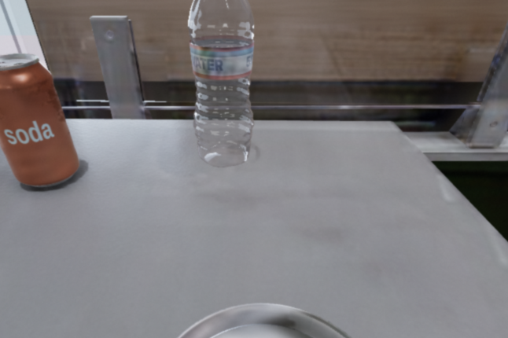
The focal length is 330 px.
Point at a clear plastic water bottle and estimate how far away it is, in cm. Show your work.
Location: (229, 106)
Edge pixels: (193, 73), (251, 73)
Size in pixels = 251 − 193 = 58 px
Real size ≈ 5.9 cm
Depth = focal length × real size / size in pixels = 330 × 5.9 / 58 = 33.6 cm
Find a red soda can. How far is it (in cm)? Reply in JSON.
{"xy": [23, 119], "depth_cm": 29.7}
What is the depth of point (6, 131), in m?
0.301
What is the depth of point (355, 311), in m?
0.226
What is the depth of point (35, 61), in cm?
29.5
